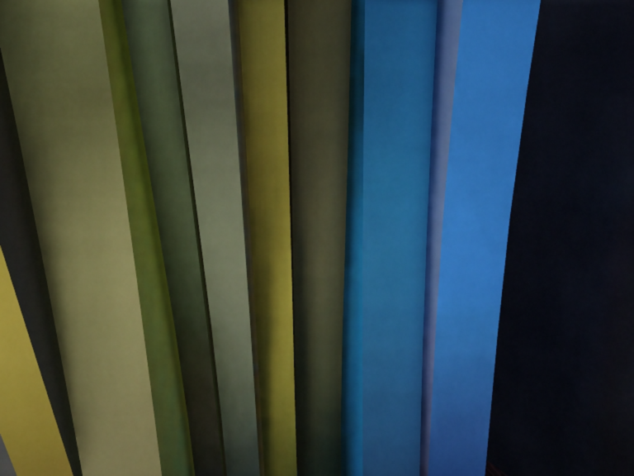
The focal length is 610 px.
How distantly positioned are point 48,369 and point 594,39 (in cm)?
8.3

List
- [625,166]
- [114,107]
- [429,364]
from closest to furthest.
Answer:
1. [114,107]
2. [429,364]
3. [625,166]

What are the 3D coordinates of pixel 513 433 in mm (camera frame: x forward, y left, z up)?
(115, -37, -37)

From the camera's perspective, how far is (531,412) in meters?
0.110

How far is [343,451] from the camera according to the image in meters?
0.084

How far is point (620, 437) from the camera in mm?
95

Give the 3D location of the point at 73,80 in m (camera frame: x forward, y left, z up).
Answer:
(0.040, 0.016, 0.010)

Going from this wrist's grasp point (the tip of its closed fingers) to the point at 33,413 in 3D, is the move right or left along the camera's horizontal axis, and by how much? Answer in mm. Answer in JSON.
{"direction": "left", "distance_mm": 16}

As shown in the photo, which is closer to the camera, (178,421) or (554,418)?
(178,421)

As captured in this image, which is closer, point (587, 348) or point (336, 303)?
point (336, 303)

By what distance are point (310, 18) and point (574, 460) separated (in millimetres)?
86

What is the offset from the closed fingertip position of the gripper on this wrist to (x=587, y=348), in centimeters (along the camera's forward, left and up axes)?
(0.0, -4.8, 1.9)

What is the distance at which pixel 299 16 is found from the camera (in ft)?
0.188

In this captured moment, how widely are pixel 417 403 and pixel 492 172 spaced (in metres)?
0.027

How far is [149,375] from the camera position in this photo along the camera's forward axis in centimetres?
4.8

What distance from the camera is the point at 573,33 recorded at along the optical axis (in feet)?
0.300

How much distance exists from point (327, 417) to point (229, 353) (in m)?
0.025

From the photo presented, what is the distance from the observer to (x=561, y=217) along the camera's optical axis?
98 mm

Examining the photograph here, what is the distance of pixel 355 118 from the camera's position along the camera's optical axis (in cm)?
6.1

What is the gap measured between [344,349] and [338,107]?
3.2 centimetres

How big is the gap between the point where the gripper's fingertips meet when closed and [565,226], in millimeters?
59

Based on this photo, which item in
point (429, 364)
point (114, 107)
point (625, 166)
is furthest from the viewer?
point (625, 166)

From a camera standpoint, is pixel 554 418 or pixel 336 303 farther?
pixel 554 418

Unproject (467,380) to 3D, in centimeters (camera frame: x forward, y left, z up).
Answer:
(6.3, -1.5, -1.5)

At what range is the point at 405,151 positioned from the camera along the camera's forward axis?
0.058 metres
